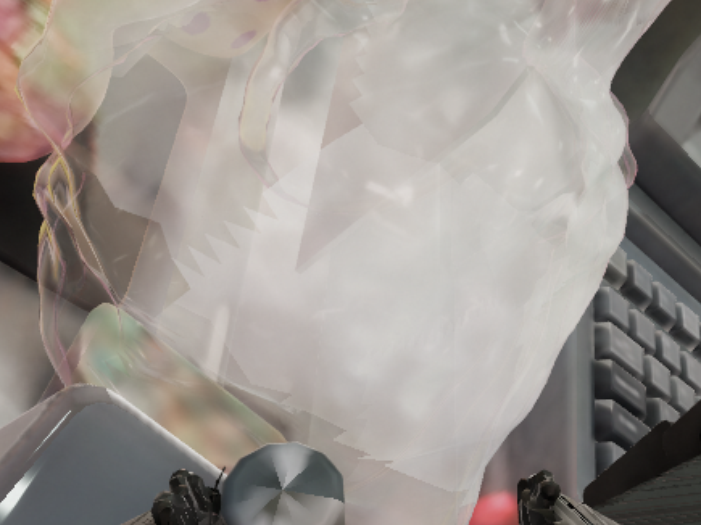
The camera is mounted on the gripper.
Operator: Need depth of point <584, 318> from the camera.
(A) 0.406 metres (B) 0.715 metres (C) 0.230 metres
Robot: A
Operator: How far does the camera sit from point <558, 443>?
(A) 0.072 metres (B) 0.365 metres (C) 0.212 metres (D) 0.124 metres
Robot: B
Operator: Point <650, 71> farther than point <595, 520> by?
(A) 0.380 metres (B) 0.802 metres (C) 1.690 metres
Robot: A
